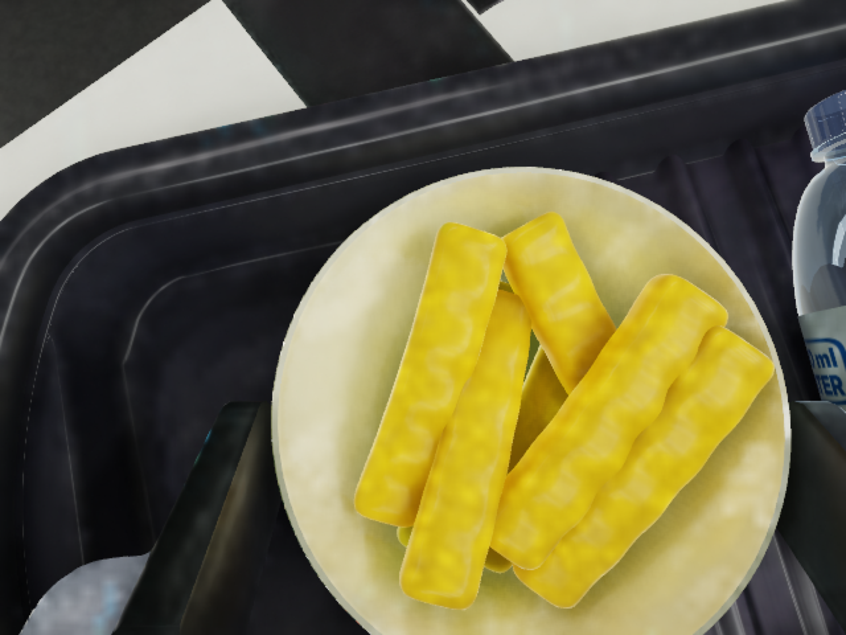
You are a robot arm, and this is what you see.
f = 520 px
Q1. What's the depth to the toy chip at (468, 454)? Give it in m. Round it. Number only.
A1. 0.08

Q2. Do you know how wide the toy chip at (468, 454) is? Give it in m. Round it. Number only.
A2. 0.01

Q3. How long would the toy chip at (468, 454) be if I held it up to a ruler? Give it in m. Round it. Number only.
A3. 0.05

